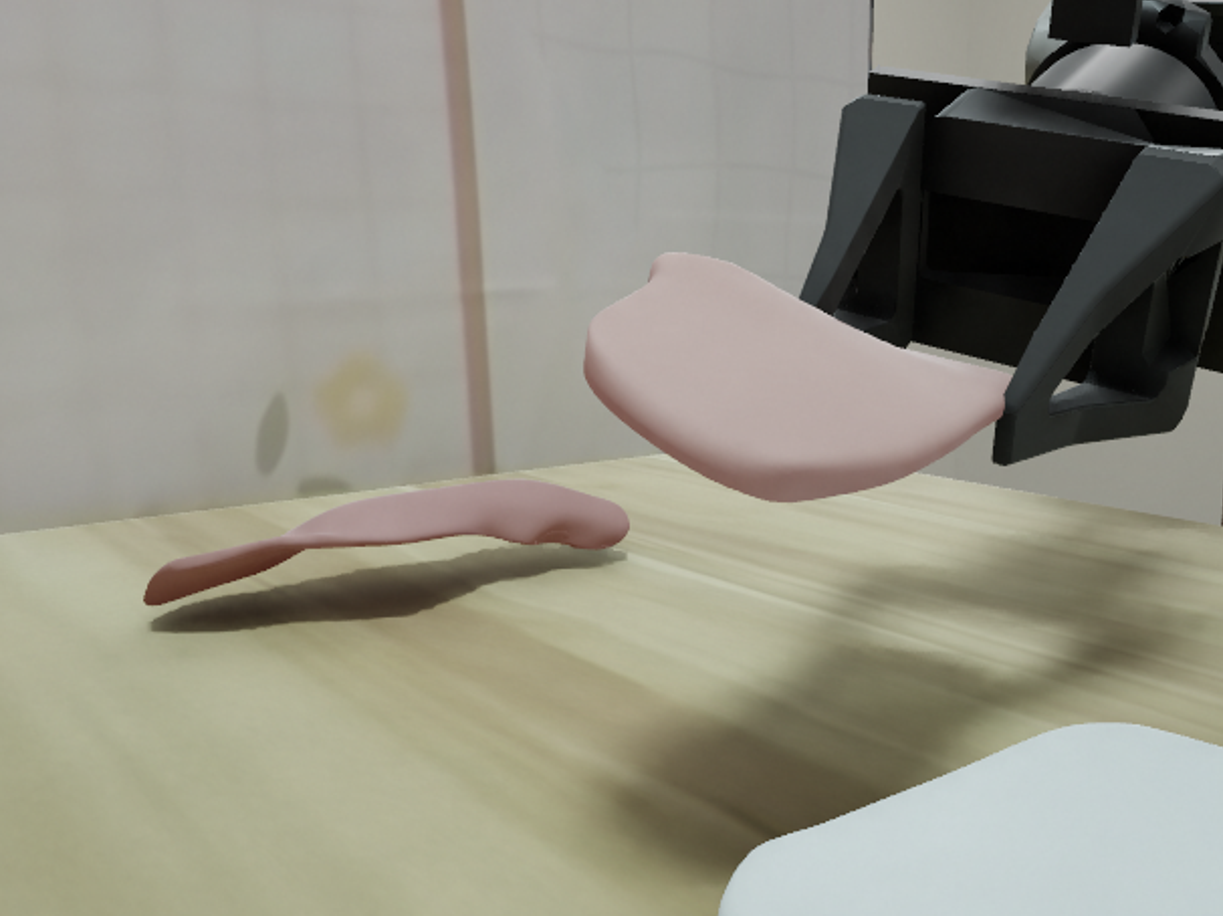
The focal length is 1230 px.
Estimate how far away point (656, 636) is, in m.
0.33
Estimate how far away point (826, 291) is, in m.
0.27
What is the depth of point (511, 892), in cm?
19.4
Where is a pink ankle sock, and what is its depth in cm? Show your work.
Pixel: (749, 356)
Endpoints: (591, 319), (940, 459)
Span in pixels = sqrt((940 - 591)^2 + (459 - 319)^2) = 376 px
Real span ≈ 6.0 cm
Distance = focal length * real span / span in pixels = 1230 * 6.0 / 376 = 19.6 cm
